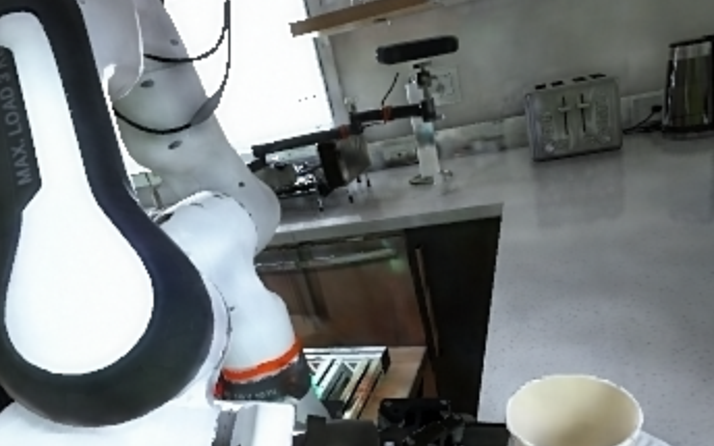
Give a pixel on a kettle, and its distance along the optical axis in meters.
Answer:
[694, 104], 1.337 meters

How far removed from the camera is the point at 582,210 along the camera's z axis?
1039 millimetres

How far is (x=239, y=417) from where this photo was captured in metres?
0.308

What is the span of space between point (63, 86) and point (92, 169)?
0.177ft

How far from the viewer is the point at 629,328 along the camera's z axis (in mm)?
600

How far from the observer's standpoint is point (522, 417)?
0.369 m

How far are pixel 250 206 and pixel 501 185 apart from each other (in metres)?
0.884

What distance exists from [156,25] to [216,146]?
0.136 meters

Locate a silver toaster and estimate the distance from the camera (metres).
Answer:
(557, 121), 1.451 metres

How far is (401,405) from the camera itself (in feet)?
1.295

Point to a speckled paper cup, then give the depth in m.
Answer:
[590, 413], 0.368 m

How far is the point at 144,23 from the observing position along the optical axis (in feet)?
1.872

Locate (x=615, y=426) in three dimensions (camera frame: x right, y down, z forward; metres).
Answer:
(0.191, 0.151, 0.351)

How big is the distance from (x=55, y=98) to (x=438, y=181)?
4.015 ft

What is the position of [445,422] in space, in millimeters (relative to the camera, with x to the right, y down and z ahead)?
(70, 157, 380)

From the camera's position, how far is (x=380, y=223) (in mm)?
1339

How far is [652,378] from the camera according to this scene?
50.5cm
